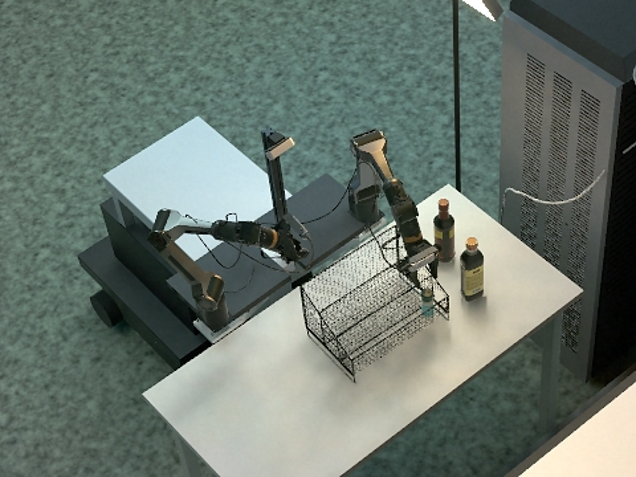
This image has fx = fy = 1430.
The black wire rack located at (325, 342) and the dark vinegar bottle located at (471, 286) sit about 0.46m from each other.
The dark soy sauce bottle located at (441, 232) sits 4.27m from the camera.
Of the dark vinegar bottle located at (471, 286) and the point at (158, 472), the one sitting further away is the point at (158, 472).
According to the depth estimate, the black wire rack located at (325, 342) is 4.13m from the camera.
